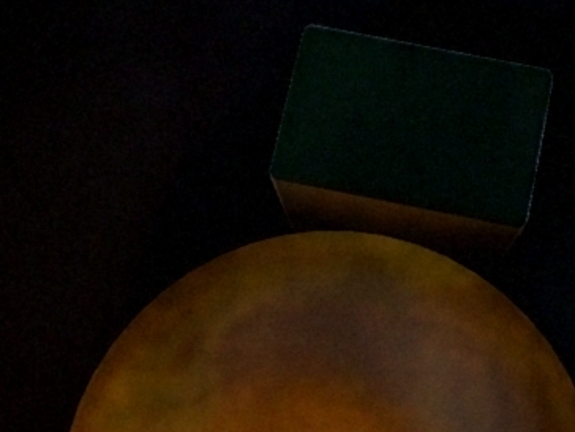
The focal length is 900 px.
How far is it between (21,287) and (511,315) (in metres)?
0.088

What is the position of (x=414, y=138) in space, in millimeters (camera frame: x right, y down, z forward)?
(20, -12, 137)

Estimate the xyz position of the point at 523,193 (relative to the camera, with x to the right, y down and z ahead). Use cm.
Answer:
(3.6, -0.3, 13.4)

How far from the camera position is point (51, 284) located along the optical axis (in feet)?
0.546

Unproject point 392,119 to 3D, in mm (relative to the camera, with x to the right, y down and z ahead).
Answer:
(16, -15, 139)

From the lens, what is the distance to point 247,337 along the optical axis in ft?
0.360

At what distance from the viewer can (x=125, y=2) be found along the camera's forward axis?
165mm

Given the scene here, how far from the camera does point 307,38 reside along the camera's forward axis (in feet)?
0.470

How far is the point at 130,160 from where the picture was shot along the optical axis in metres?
0.175

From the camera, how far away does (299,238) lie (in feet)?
0.418

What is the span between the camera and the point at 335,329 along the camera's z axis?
0.108m

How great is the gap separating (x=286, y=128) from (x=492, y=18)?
0.055m

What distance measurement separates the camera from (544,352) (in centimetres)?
11.9

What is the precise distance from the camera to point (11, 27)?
15.6cm
